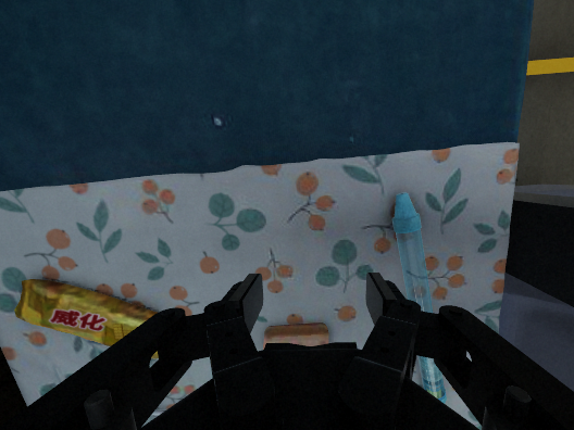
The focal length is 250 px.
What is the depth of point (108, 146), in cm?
29.0
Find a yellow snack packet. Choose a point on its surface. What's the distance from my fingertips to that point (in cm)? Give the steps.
Where the fingertips would meet: at (314, 289), depth ≈ 15.1 cm
Yellow snack packet: at (108, 313), depth ≈ 31.5 cm
Forward = object depth − fingertip depth = 31.5 − 15.1 = 16.4 cm
Right of the fingertips ≈ -26.7 cm
Down from the fingertips ≈ 6.6 cm
Total distance = √(forward² + right² + down²) = √(16.4² + (-26.7)² + 6.6²) = 32.0 cm
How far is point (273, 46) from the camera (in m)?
0.267
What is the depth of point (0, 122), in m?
0.282
